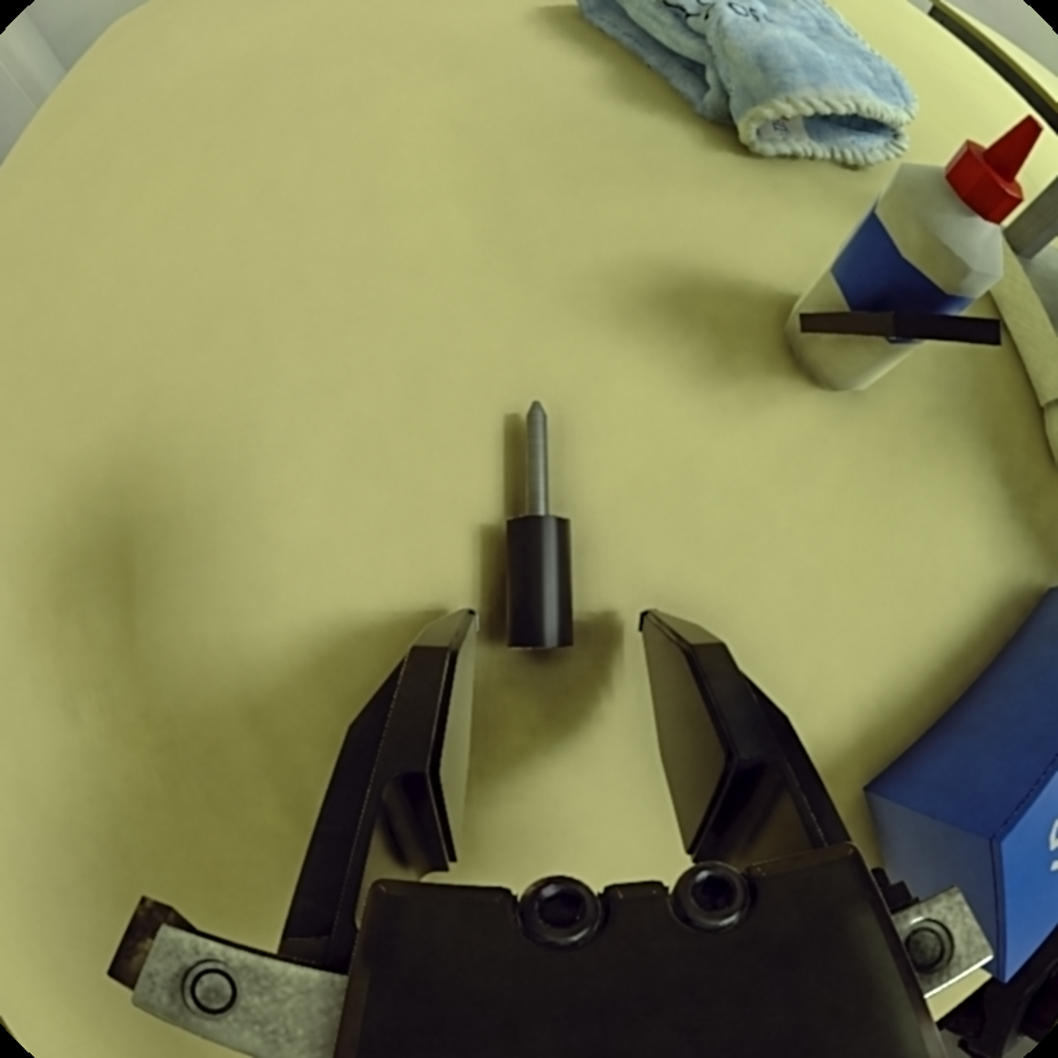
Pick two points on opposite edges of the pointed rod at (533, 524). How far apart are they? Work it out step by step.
Real span ≈ 1.4 cm
Endpoints: (505, 525), (570, 524)
Span in pixels = √((570 − 505)² + (525 − 524)²) = 65 px
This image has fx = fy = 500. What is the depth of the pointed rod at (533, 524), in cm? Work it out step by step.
Depth = focal length × real span / span in pixels = 500 × 1.4 / 65 = 10.8 cm
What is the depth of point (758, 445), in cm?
12.2
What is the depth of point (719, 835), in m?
0.061
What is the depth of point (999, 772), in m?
0.069
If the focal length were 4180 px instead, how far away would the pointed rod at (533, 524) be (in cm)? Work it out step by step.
Depth = focal length × real span / span in pixels = 4180 × 1.4 / 65 = 90.0 cm
